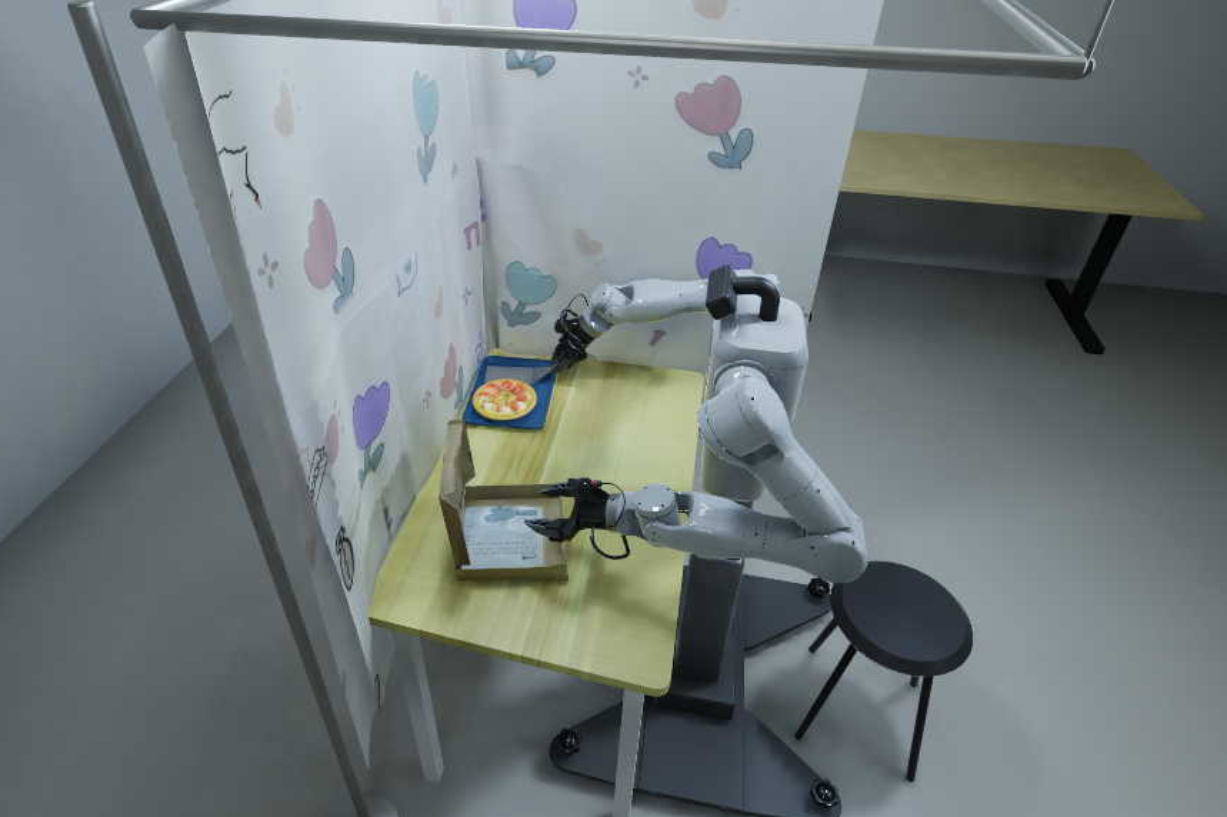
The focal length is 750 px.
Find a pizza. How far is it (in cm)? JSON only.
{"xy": [497, 400], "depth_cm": 197.6}
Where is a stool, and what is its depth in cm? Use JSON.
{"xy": [900, 602], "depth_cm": 181.5}
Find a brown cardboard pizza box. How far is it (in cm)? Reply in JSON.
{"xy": [454, 463], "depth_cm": 145.4}
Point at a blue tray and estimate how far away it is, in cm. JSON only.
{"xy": [544, 387], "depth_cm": 204.9}
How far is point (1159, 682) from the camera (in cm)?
214.3
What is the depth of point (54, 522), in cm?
264.0
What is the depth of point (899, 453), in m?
2.914
